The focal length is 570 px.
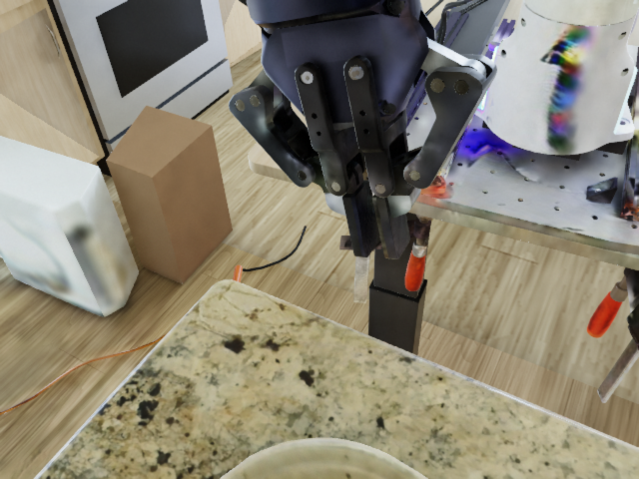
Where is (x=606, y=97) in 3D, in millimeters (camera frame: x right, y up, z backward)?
(303, 150, -602)

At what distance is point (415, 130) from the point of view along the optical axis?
0.76 meters

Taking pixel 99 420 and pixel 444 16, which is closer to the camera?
pixel 99 420

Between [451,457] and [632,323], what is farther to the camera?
[632,323]

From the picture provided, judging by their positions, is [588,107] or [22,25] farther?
[22,25]

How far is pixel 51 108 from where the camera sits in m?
1.90

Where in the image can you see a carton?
[180, 222]

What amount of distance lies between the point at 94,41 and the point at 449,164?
5.430ft

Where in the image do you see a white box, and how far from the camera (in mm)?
(69, 257), 1593 mm

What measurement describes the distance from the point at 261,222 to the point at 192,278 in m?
0.34

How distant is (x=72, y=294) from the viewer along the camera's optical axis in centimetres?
174.2

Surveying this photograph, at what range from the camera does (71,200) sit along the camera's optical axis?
1492 mm

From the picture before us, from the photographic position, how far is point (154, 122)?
1.75 m

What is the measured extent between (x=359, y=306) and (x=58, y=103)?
3.982 feet

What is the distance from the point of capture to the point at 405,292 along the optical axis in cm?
87.4

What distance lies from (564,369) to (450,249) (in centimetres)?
52.4

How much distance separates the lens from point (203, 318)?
0.57 metres

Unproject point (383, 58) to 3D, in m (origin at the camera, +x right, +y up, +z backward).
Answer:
(0.027, 0.077, -0.243)

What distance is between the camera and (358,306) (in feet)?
5.70
